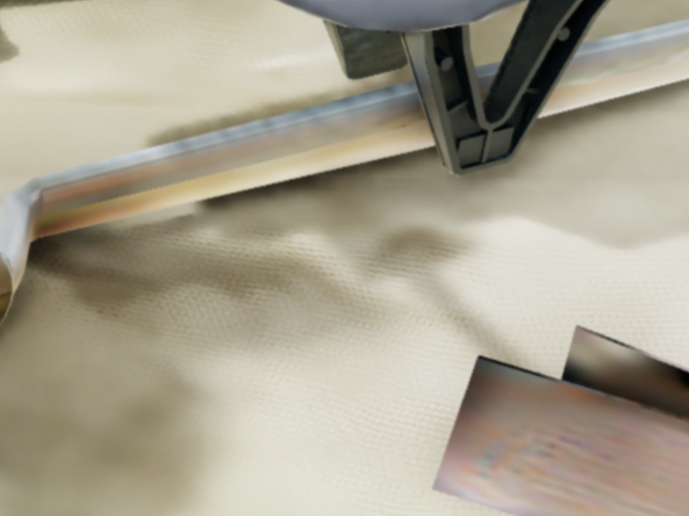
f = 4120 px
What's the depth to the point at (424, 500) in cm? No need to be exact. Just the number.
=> 71
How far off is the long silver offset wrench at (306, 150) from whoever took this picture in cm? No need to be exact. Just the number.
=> 78
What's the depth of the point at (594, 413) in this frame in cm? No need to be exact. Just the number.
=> 71
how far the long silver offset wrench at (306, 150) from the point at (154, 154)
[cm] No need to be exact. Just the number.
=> 3
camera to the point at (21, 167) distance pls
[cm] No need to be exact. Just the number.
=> 80
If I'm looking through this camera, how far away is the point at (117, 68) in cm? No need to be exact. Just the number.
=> 83
